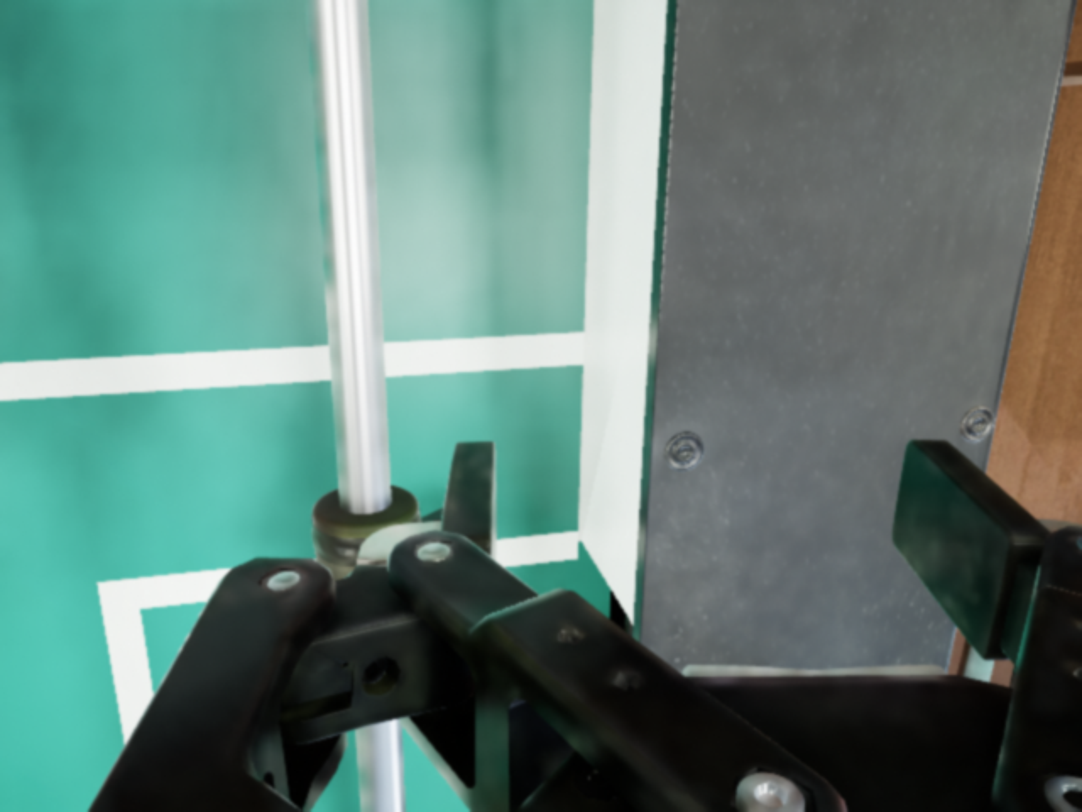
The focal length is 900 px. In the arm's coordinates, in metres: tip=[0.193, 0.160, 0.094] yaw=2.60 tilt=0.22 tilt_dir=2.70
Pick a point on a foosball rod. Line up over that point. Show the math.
Foosball rod: at (347, 32)
Going straight down, the gripper lands at: (496, 276)
Offset right in the picture: about -0.055 m
Offset up in the picture: about 0.081 m
Picture right, in the arm's axes = (cos(yaw), sin(yaw)) = (cos(2.60), sin(2.60)) = (-0.857, 0.516)
Picture up, in the arm's axes = (-sin(yaw), cos(yaw)) = (-0.516, -0.857)
Move = offset right * picture right + offset up * picture up = -0.055 * (-0.857, 0.516) + 0.081 * (-0.516, -0.857) = (0.005, -0.098) m
Goal = tip + move = (0.193, 0.160) + (0.005, -0.098) = (0.198, 0.062) m
Distance to move = sqrt(0.005^2 + (-0.098)^2) = 0.098 m
Lined up before moving (within 0.02 m)? 0.098 >= 0.02, so no
